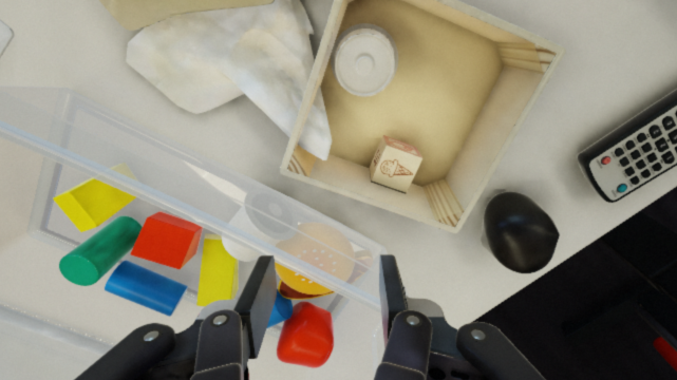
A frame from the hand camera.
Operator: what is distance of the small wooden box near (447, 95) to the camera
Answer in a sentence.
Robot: The range from the camera to the small wooden box near (447, 95) is 0.254 m.
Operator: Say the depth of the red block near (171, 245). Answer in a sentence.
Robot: The estimated depth of the red block near (171, 245) from the camera is 0.286 m.
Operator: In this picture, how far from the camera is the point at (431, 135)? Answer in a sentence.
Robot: The estimated depth of the point at (431, 135) from the camera is 0.268 m.
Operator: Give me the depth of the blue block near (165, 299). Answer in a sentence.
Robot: In this image, the depth of the blue block near (165, 299) is roughly 0.315 m.
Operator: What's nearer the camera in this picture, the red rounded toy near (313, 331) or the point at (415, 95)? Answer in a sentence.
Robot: Between the red rounded toy near (313, 331) and the point at (415, 95), the lens is nearest to the point at (415, 95).
